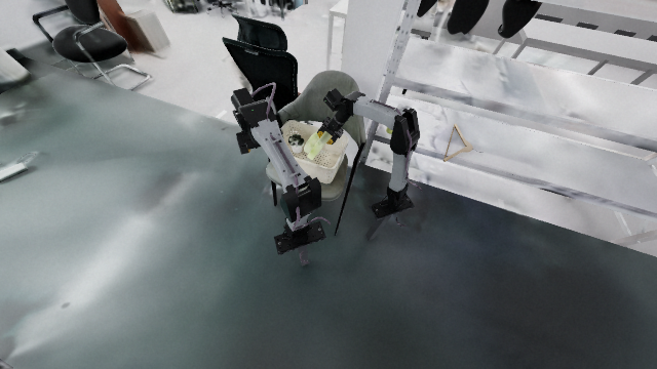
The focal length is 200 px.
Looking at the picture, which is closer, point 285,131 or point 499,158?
point 285,131

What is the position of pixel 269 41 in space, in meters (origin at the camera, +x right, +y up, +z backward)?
(-0.365, 0.886, -1.240)

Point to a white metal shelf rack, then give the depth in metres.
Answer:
(492, 137), 1.526 metres

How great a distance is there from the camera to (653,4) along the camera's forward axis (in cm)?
65.9

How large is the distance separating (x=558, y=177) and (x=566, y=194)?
0.374 ft

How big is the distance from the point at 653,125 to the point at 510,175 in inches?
22.84

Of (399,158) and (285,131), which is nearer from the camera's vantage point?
(399,158)

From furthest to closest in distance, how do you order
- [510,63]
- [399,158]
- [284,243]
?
1. [510,63]
2. [284,243]
3. [399,158]

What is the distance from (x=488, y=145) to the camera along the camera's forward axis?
4.853ft

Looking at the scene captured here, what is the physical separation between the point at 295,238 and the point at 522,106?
1.297 metres

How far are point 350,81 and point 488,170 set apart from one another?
1.136 meters

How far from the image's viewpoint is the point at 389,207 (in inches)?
37.04

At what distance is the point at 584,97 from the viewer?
1108mm

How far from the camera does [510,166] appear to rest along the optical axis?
137.6 cm

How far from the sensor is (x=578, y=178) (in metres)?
1.353

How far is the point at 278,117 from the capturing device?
105.2 centimetres

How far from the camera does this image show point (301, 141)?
1083 millimetres

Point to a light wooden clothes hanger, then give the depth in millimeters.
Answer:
(466, 149), 1417 millimeters

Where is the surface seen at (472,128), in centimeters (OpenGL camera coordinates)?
(113.0, 43.8, -157.1)
